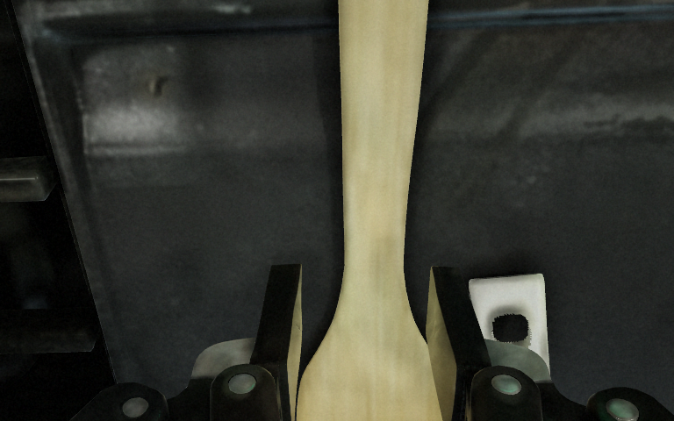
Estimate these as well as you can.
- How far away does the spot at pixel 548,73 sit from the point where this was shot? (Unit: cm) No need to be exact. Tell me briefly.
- 18 cm from the camera.
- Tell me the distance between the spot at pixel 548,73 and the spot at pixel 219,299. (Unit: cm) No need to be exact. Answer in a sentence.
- That's roughly 13 cm.
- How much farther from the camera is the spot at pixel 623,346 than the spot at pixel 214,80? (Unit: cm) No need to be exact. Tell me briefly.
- 4 cm.
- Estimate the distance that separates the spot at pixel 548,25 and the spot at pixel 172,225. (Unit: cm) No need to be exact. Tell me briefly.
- Straight line: 13 cm.
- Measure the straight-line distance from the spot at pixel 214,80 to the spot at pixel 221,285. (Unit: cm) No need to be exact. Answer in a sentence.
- I'd say 7 cm.
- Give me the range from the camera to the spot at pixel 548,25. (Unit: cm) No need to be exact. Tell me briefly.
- Looks like 18 cm.
